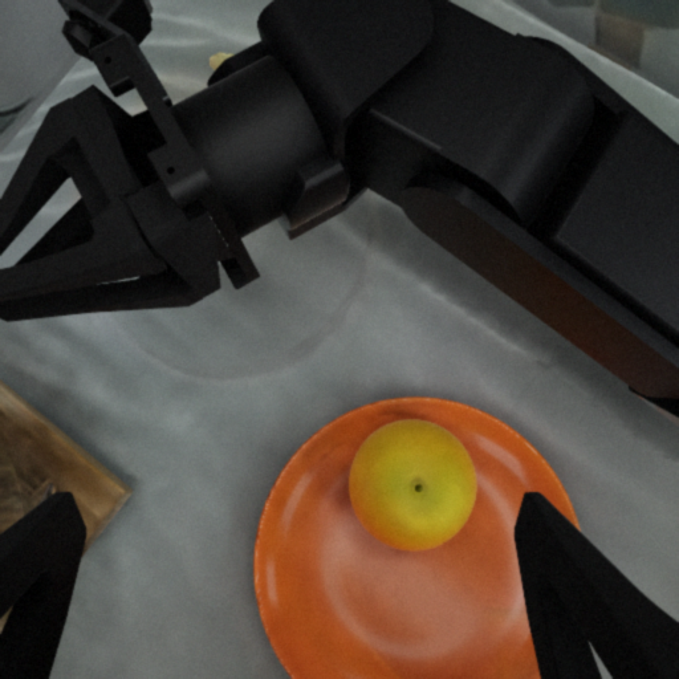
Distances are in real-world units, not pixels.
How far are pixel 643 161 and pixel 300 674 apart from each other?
0.321m

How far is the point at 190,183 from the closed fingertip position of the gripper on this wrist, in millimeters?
108

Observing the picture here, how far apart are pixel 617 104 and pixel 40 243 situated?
24.0 centimetres

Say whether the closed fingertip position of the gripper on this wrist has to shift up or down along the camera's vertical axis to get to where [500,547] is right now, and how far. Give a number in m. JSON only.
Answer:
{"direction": "down", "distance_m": 0.095}

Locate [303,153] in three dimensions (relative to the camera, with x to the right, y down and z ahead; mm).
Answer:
(-14, -70, 210)

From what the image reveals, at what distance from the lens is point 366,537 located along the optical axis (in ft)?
1.179

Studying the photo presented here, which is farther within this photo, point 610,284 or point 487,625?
point 487,625

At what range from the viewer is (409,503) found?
30.6cm

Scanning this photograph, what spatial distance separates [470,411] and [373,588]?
0.127 meters

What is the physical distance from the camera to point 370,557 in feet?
1.171

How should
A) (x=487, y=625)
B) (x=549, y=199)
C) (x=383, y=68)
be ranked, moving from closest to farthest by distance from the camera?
(x=383, y=68) → (x=549, y=199) → (x=487, y=625)

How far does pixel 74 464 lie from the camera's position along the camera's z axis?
13.71 inches

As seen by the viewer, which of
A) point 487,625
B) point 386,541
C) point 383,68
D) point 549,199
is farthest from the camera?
point 487,625

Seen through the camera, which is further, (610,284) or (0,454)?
(0,454)

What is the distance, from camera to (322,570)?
356 millimetres

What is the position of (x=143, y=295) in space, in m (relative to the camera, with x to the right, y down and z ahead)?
(-0.082, -0.019, 0.234)

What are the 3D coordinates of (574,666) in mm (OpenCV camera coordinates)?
(42, 59, 101)

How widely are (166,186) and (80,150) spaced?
53 millimetres

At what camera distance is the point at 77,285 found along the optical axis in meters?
0.205

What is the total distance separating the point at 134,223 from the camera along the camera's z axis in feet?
0.620

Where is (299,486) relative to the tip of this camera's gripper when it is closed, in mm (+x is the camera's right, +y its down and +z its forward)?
(-17, 57, 240)

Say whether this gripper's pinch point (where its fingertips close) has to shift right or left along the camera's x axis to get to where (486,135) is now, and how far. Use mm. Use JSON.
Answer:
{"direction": "right", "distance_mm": 61}

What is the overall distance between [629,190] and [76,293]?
0.726ft

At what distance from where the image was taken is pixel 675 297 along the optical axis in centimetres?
21.1

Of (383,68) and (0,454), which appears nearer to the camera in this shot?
(383,68)

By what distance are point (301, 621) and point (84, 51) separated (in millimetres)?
326

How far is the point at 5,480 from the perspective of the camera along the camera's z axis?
32.9 centimetres
